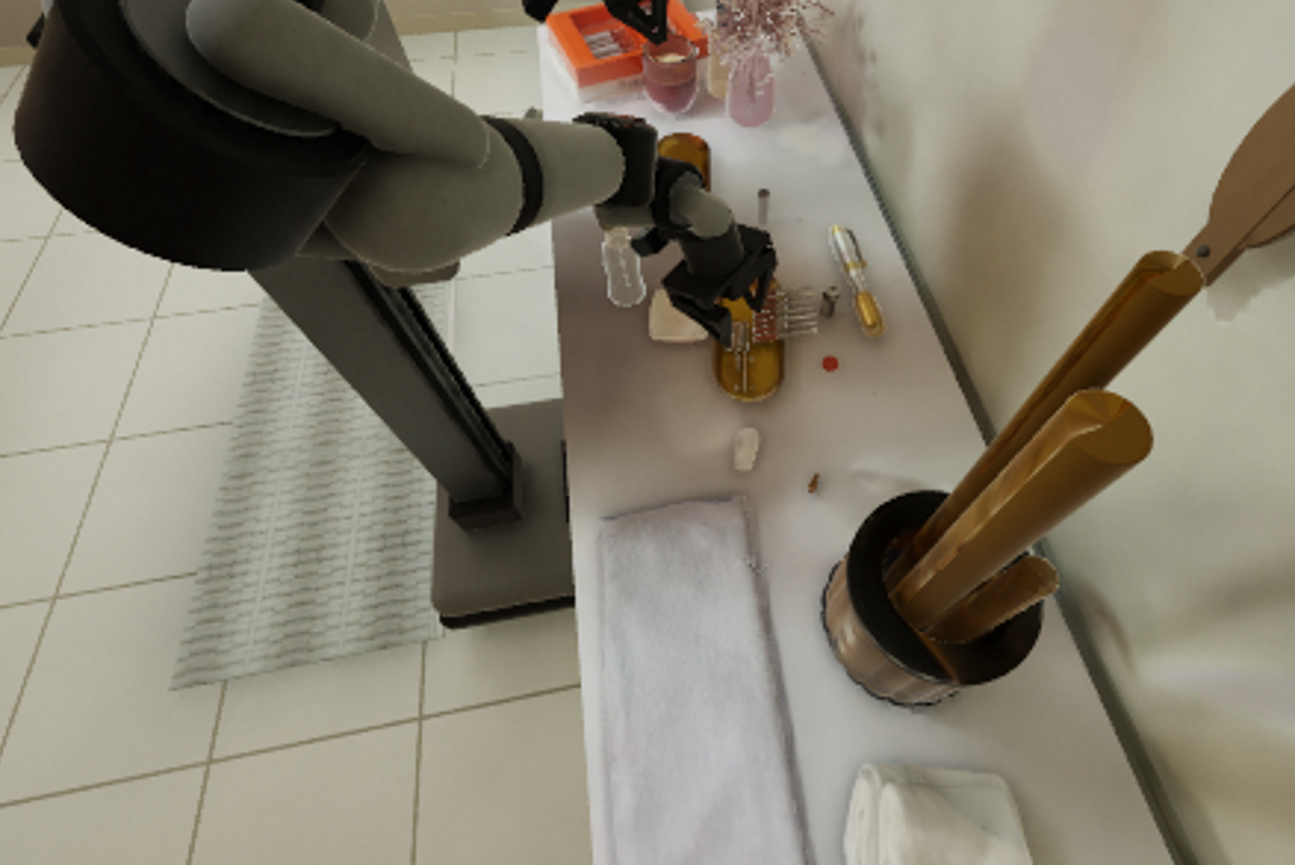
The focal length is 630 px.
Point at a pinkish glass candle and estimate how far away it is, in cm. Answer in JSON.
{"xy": [679, 81], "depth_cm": 99.0}
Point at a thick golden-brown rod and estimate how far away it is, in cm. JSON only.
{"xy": [1072, 459], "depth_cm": 26.8}
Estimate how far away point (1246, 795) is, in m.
0.476
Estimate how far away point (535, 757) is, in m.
1.302
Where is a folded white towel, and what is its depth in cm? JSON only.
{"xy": [951, 828], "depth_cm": 49.0}
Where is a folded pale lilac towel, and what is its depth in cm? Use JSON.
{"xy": [709, 834], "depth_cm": 52.5}
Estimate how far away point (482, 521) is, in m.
1.314
